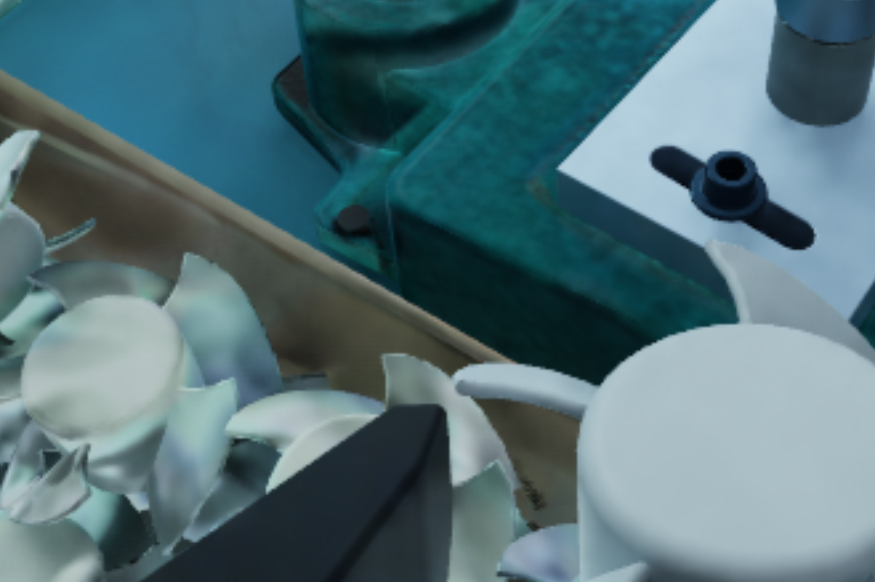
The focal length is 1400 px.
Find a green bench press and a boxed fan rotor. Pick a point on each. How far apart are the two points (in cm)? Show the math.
Green bench press: pixel (490, 205), depth ≈ 27.4 cm
Boxed fan rotor: pixel (115, 429), depth ≈ 20.0 cm
Gap across the image ≈ 5.4 cm
Depth gap = 27.4 - 20.0 = 7.4 cm
Total distance = √(gap across the image² + depth gap²) = √(5.4² + 7.4²) = 9.2 cm
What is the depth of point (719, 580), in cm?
8.4
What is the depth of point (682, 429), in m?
0.093
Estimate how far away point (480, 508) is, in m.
0.194
